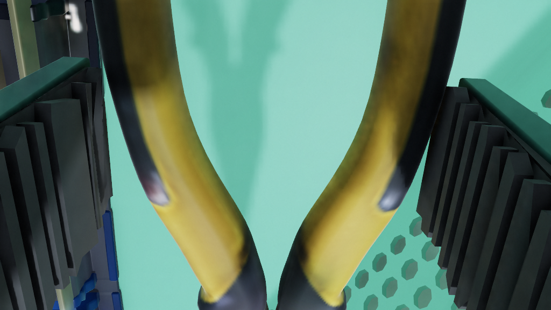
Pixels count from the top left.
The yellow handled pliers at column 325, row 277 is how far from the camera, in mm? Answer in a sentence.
From the lens, the yellow handled pliers at column 325, row 277 is about 90 millimeters away.
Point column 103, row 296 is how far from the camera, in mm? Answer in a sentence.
From the lens, point column 103, row 296 is about 219 millimeters away.
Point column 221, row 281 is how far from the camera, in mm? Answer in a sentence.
From the lens, point column 221, row 281 is about 91 millimeters away.
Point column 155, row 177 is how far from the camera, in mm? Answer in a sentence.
From the lens, point column 155, row 177 is about 81 millimeters away.
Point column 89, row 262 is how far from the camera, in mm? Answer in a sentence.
From the lens, point column 89, row 262 is about 209 millimeters away.
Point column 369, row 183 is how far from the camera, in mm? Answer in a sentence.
From the lens, point column 369, row 183 is about 81 millimeters away.
